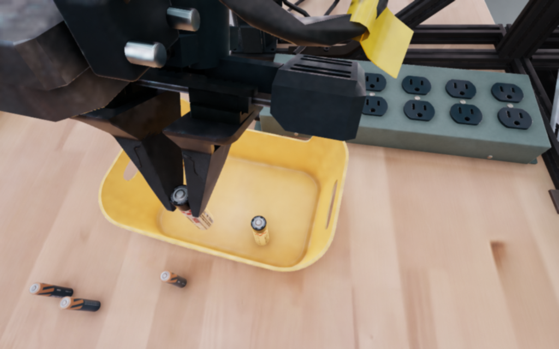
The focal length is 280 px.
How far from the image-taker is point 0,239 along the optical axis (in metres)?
0.32

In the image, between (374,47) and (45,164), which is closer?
(374,47)

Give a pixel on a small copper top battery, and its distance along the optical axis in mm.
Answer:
(163, 277), 247 mm

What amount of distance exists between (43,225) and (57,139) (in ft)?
0.40

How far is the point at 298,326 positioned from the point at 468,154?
0.27m

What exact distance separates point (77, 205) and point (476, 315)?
1.413 ft

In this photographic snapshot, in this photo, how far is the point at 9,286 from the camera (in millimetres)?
291

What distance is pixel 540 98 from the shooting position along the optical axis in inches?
14.04

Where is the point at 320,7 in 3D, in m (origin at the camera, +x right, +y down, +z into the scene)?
(0.070, -0.287, 0.490)

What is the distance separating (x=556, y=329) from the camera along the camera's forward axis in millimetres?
253

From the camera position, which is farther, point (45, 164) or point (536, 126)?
point (45, 164)

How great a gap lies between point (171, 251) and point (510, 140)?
380 millimetres

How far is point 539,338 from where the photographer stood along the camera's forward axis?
0.822 feet

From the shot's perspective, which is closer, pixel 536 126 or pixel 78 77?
pixel 78 77

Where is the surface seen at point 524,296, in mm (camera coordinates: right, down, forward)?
(230, 114, 267)

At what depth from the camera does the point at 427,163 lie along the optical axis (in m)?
0.34

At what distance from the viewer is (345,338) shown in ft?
0.84

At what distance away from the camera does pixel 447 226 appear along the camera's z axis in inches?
11.85
